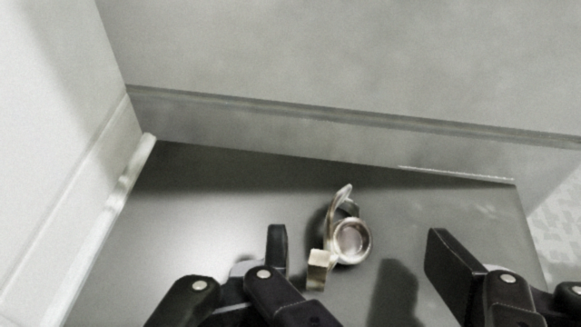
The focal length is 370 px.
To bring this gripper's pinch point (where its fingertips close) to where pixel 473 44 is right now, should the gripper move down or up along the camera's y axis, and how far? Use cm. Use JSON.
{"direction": "up", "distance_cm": 8.2}

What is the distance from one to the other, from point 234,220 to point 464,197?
124 mm

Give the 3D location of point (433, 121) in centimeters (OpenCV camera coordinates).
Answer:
(7.0, -2.1, 18.4)

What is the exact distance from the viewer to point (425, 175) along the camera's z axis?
0.211 meters

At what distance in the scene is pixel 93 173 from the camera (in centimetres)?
16.9

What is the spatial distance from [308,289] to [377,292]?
3.1cm

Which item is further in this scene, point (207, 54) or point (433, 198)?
point (433, 198)

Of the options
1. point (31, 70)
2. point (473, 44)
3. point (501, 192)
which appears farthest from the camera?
point (501, 192)

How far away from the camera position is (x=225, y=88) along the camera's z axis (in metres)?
0.182

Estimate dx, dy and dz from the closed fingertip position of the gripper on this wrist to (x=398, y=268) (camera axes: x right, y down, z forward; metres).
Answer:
(0.023, 0.015, 0.009)

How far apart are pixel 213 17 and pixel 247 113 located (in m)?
0.053

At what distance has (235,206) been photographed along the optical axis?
191mm

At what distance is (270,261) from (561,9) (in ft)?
0.455

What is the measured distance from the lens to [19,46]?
0.118 metres

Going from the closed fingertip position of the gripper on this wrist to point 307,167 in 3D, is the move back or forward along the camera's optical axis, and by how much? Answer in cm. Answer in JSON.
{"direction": "forward", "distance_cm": 4.4}

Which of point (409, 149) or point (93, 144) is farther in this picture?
point (409, 149)

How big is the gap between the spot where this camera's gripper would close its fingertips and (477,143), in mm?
85

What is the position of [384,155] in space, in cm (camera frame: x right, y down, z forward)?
(5.2, -0.4, 20.6)

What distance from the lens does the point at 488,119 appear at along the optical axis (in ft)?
0.587

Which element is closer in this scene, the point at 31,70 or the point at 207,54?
the point at 31,70

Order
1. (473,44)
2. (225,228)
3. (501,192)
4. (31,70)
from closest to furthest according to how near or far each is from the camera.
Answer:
(31,70), (473,44), (225,228), (501,192)

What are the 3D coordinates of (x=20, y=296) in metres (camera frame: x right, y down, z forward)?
(-0.097, 0.048, 0.133)

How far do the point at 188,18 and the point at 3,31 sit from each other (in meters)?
0.065

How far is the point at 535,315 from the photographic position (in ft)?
0.301

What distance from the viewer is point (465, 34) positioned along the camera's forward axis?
147 mm

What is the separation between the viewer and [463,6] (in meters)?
0.139

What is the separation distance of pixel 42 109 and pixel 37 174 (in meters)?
0.023
